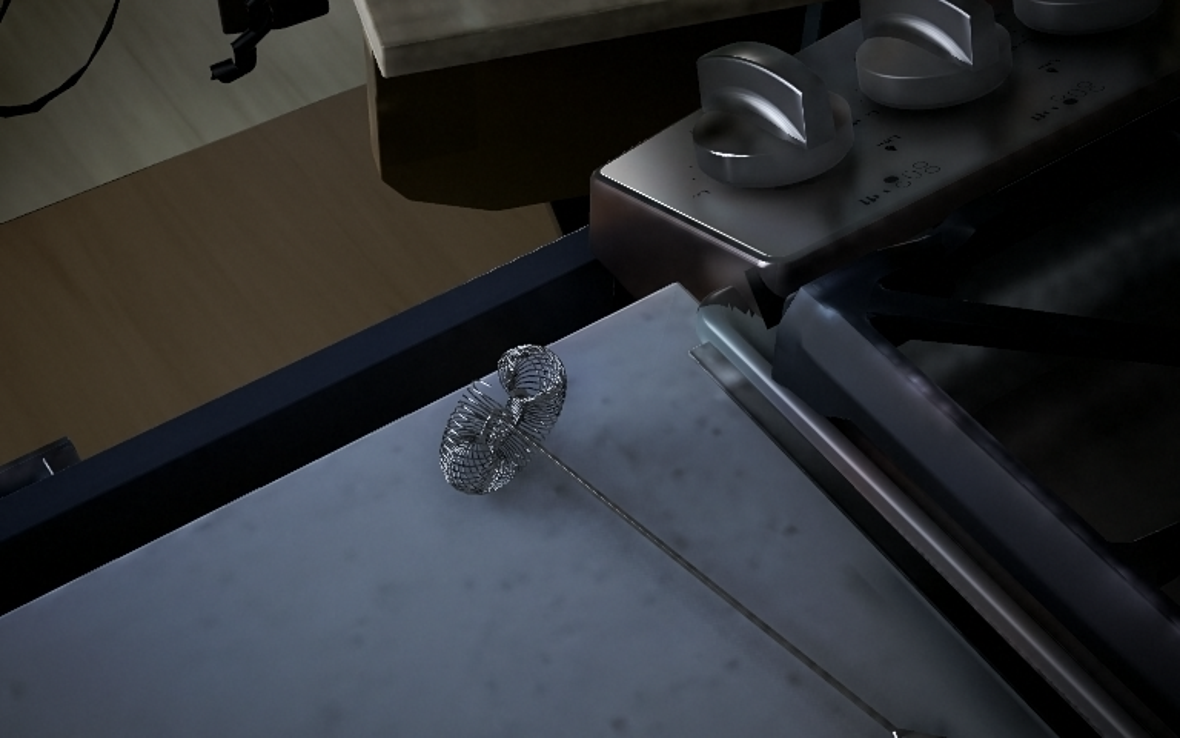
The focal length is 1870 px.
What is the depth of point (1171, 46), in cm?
62.0
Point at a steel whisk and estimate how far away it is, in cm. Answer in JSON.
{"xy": [509, 429], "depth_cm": 52.4}
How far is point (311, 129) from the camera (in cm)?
199.9
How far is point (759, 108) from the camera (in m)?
0.587
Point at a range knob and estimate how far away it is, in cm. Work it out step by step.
Location: (741, 86)
Edges: (703, 114), (850, 114)
Size in the image = 850 - 703 = 147 px
Physical size ~ 4.8 cm
Distance = focal length * physical size / size in the image = 1870 * 4.8 / 147 = 61.1 cm
